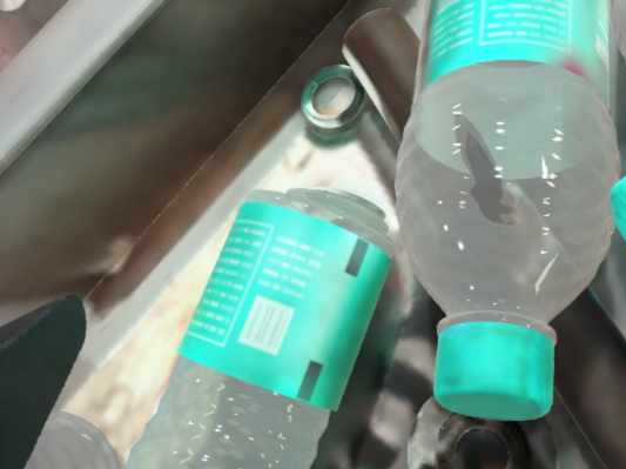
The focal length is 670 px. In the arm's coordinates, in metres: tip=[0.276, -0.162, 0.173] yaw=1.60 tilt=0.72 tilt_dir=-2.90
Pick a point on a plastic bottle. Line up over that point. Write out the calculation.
Plastic bottle: at (317, 276)
Spot straight below the gripper: (437, 344)
Offset right in the picture ≈ -0.040 m
Offset up in the picture ≈ 0.025 m
Picture right, in the arm's axes = (cos(yaw), sin(yaw)) = (cos(1.60), sin(1.60)) = (-0.029, 1.000)
Picture up, in the arm's axes = (-sin(yaw), cos(yaw)) = (-1.000, -0.029)
Move = offset right × picture right + offset up × picture up = -0.040 × (-0.029, 1.000) + 0.025 × (-1.000, -0.029) = (-0.024, -0.041) m
Goal = tip + move = (0.276, -0.162) + (-0.024, -0.041) = (0.252, -0.203) m
Distance to move = √((-0.024)² + (-0.041)²) = 0.048 m
Lined up before the move (within 0.02 m)? 0.048 ≥ 0.02, so no
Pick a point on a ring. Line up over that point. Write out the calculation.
Ring: at (308, 105)
Spot straight below the gripper: (437, 344)
Offset right in the picture ≈ -0.060 m
Offset up in the picture ≈ 0.110 m
Picture right, in the arm's axes = (cos(yaw), sin(yaw)) = (cos(1.60), sin(1.60)) = (-0.029, 1.000)
Picture up, in the arm's axes = (-sin(yaw), cos(yaw)) = (-1.000, -0.029)
Move = offset right × picture right + offset up × picture up = -0.060 × (-0.029, 1.000) + 0.110 × (-1.000, -0.029) = (-0.108, -0.063) m
Goal = tip + move = (0.276, -0.162) + (-0.108, -0.063) = (0.168, -0.225) m
Distance to move = √((-0.108)² + (-0.063)²) = 0.125 m
Lined up before the move (within 0.02 m)? 0.125 ≥ 0.02, so no
